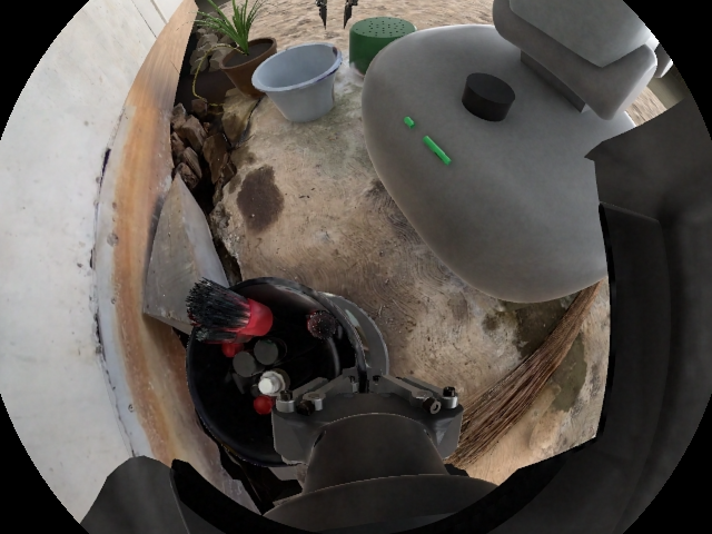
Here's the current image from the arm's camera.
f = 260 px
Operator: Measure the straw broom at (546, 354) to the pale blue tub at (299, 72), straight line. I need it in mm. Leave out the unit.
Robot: 897
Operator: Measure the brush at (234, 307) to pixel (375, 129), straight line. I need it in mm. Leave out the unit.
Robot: 299
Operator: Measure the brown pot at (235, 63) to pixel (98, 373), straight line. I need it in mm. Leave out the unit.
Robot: 819
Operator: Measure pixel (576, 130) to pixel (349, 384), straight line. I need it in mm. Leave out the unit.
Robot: 397
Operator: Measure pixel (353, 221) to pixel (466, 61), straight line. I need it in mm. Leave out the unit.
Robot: 358
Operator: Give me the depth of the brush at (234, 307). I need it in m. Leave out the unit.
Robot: 0.185
